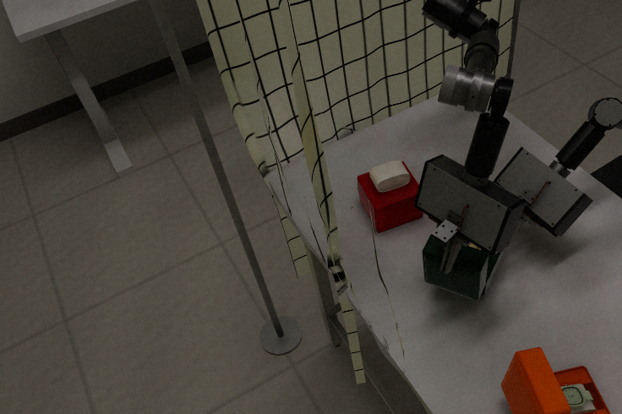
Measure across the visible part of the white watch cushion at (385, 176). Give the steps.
Actual size ~ 6.9 cm
Endpoints: (372, 181), (406, 170)
Size in pixels = sqrt((406 - 372)**2 + (181 - 170)**2) = 36 px
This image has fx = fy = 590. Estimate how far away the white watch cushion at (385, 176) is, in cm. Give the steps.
Distance = focal length * actual size / size in pixels = 590 * 6.9 / 36 = 113.1 cm
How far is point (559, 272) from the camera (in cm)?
110.2
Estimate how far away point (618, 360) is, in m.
0.98
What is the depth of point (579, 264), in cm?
110.8
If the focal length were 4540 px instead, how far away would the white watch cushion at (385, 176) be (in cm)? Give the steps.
Distance = focal length * actual size / size in pixels = 4540 * 6.9 / 36 = 870.2 cm
